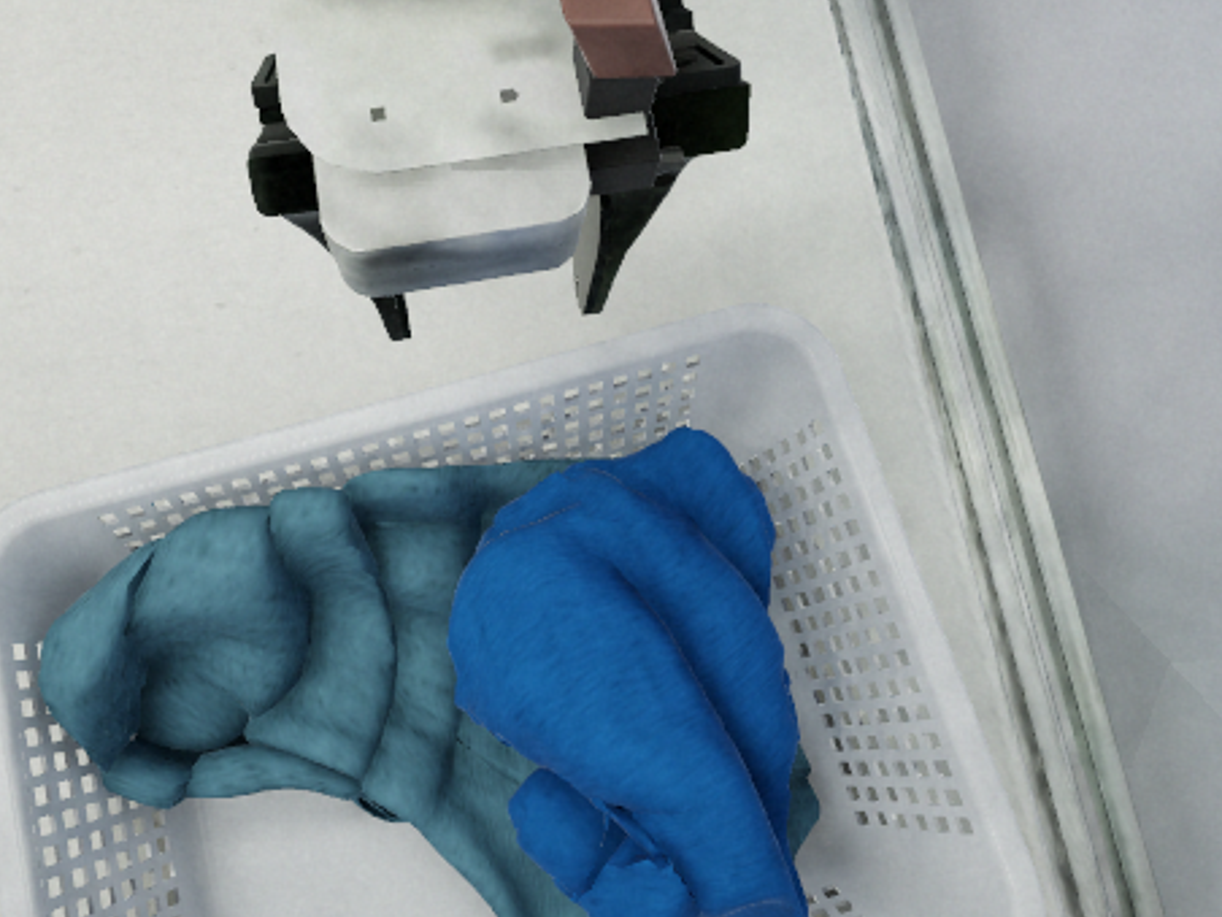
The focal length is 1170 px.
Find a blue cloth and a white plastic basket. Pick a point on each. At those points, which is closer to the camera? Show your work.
Blue cloth: at (688, 723), depth ≈ 39.9 cm
White plastic basket: at (17, 574), depth ≈ 45.5 cm
Comparison: 39.9 < 45.5
Closer to the camera: blue cloth
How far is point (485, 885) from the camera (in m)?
0.48
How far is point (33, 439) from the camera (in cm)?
56.2
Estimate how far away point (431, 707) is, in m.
0.50
